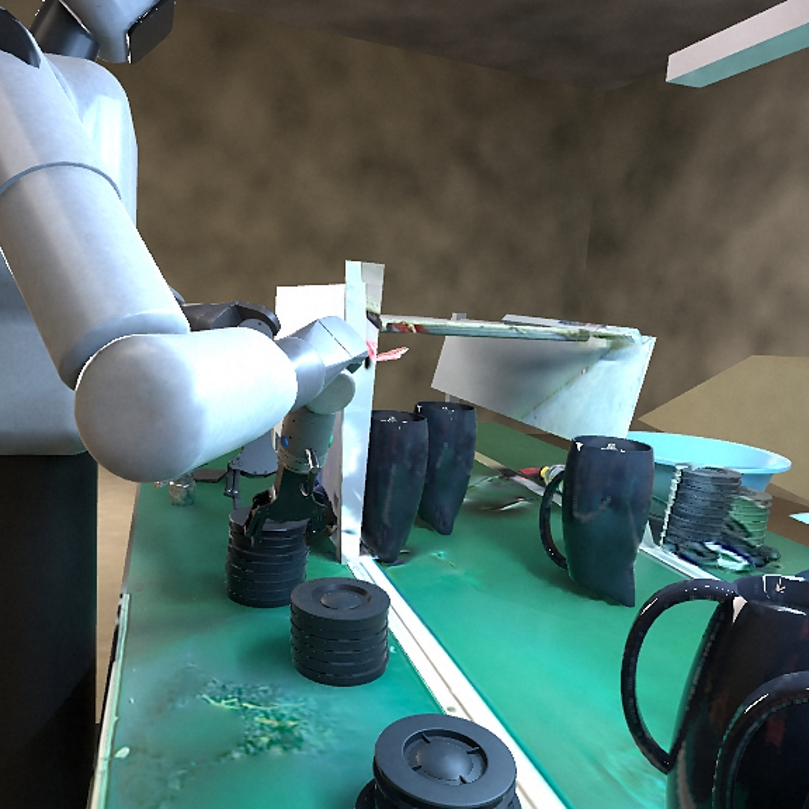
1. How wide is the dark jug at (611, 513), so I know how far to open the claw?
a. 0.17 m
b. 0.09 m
a.
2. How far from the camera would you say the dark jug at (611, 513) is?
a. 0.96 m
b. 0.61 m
a.
